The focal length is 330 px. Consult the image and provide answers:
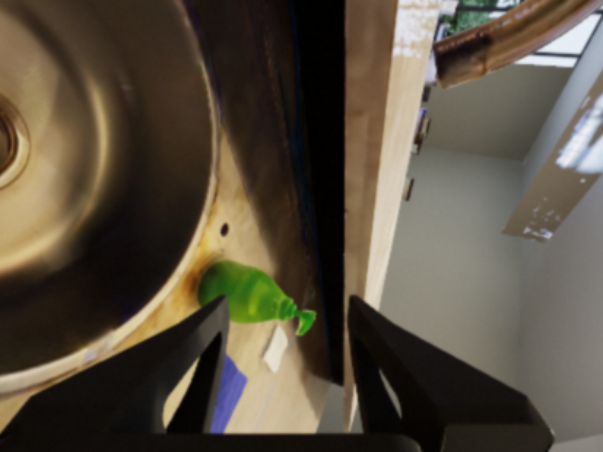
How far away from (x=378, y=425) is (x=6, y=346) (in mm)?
345

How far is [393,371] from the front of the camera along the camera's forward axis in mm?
78

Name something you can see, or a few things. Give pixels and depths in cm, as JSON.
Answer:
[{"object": "white cloth", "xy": [273, 347], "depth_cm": 84.0}, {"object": "green soap pump bottle", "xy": [263, 292], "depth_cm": 45.8}]

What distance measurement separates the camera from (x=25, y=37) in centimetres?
34.9

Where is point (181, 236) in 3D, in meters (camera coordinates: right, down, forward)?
(-0.157, 0.015, 0.435)

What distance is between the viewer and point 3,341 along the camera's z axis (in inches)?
11.50

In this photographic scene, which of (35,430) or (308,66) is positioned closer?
(35,430)

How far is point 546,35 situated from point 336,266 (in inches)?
40.27

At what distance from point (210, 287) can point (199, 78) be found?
26.7 centimetres

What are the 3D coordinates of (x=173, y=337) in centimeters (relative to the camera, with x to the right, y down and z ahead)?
(-3.4, 3.0, 8.6)

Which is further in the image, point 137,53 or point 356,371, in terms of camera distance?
point 137,53

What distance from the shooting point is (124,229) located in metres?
0.453

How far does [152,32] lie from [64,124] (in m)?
0.157

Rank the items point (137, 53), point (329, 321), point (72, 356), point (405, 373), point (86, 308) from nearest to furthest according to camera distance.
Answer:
point (405, 373), point (72, 356), point (86, 308), point (137, 53), point (329, 321)

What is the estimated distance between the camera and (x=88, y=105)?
0.423 meters

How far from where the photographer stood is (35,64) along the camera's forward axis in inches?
14.31

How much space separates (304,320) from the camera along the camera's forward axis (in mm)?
452

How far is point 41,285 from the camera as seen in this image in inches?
15.14
